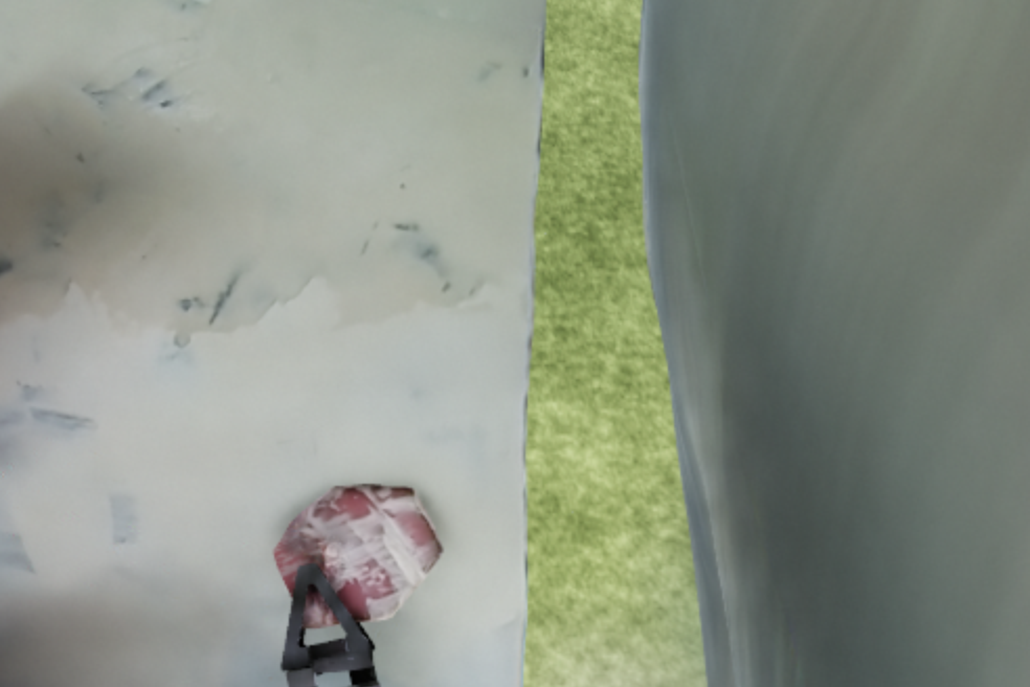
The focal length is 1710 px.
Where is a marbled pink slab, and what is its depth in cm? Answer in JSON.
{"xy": [365, 560], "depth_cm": 129.1}
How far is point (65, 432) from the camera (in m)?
1.276
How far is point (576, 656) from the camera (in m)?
2.941
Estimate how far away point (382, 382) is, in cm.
125.7
